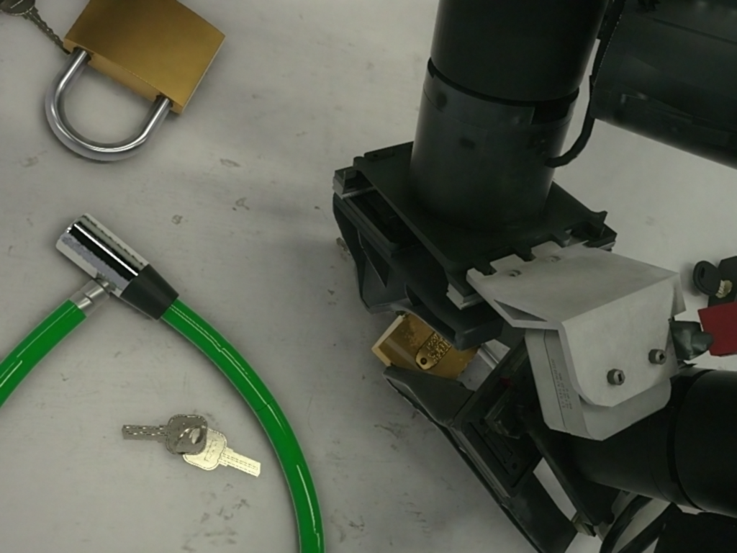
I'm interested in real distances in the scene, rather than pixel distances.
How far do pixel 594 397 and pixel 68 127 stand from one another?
283mm

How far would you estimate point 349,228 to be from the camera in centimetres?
34.6

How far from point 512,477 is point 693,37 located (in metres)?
0.209

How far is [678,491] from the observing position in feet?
0.914

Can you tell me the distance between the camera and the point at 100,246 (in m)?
0.343

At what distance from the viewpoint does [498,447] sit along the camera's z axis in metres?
0.324

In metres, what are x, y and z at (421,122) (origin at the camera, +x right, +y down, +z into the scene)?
(0.020, -0.059, 0.273)

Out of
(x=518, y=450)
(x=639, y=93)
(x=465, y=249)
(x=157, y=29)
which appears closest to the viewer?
(x=639, y=93)

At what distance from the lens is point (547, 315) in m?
0.231

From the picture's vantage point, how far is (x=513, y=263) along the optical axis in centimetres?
27.0

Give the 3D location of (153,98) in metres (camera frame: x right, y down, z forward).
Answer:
(-0.117, -0.097, 0.387)

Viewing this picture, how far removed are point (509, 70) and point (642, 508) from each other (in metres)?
0.221

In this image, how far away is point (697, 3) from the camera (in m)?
0.200

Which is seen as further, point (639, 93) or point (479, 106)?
point (479, 106)

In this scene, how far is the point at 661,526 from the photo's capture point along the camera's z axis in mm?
285

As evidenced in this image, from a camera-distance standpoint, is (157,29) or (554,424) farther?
(157,29)

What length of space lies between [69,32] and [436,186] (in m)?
0.223
